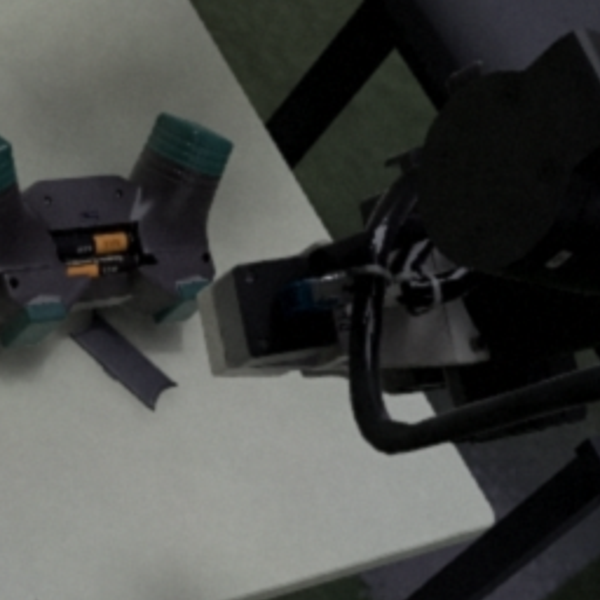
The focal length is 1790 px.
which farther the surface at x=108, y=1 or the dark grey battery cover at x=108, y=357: The surface at x=108, y=1
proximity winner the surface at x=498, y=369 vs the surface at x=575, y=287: The surface at x=575, y=287
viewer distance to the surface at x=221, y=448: 31.6 inches
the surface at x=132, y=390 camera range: 31.1 inches
